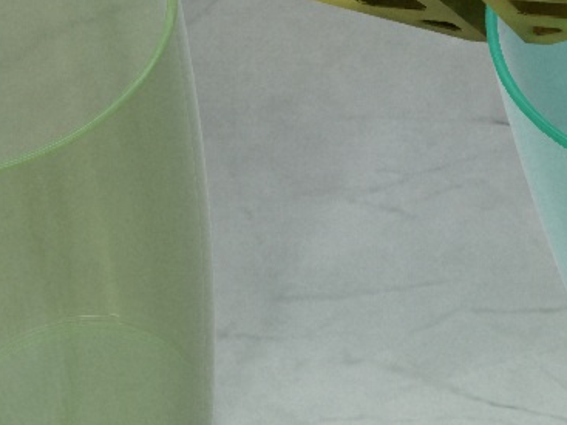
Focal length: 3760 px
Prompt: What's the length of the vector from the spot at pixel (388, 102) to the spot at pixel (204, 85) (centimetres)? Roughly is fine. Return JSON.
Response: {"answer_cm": 4}

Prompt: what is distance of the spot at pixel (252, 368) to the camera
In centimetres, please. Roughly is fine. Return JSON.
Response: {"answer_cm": 76}

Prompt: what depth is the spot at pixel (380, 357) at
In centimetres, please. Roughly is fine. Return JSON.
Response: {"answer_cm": 76}

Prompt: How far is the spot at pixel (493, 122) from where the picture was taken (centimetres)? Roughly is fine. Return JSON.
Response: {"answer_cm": 80}

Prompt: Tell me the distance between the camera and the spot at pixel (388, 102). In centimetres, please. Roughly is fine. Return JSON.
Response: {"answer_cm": 81}

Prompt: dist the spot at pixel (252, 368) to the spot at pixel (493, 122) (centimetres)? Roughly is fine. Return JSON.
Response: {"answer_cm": 8}

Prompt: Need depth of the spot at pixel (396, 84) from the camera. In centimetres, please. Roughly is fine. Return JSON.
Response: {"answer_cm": 81}

